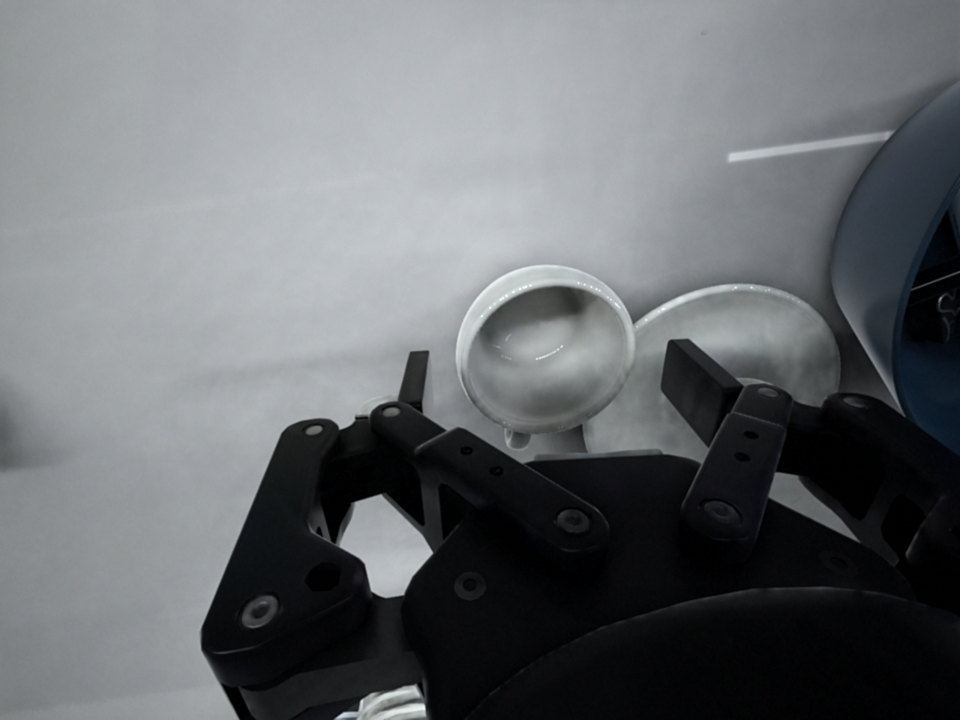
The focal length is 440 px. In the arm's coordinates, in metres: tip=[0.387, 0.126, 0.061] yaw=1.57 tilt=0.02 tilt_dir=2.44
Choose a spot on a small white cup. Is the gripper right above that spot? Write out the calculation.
Small white cup: pixel (580, 355)
Where the gripper would land: (530, 326)
Error right in the picture ≈ 0.020 m
Error up in the picture ≈ -0.008 m
Picture right, in the arm's axes = (cos(yaw), sin(yaw)) = (cos(1.57), sin(1.57)) = (0.001, 1.000)
Picture up, in the arm's axes = (-sin(yaw), cos(yaw)) = (-1.000, 0.001)
Move = error right × picture right + error up × picture up = 0.020 × (0.001, 1.000) + (-0.008) × (-1.000, 0.001) = (0.008, 0.020) m
Target = tip + move = (0.387, 0.126) + (0.008, 0.020) = (0.395, 0.146) m
Distance to move = √(0.008² + 0.020²) = 0.022 m
Lined up (within 0.02 m)? 0.022 ≥ 0.02, so no
